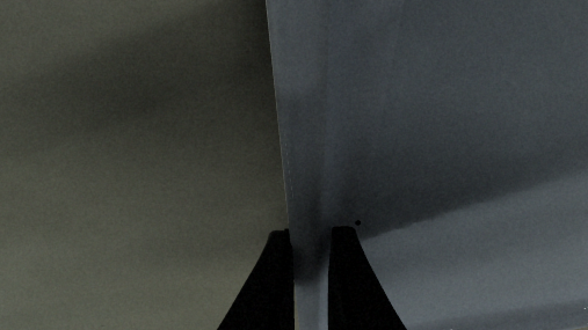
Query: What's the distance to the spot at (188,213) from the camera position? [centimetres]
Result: 15cm.
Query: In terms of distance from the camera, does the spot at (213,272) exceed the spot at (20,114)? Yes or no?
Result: Yes.
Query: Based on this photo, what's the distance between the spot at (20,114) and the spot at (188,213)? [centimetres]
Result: 6cm.
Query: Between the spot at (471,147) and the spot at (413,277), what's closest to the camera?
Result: The spot at (471,147).
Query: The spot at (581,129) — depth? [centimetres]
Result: 9cm.
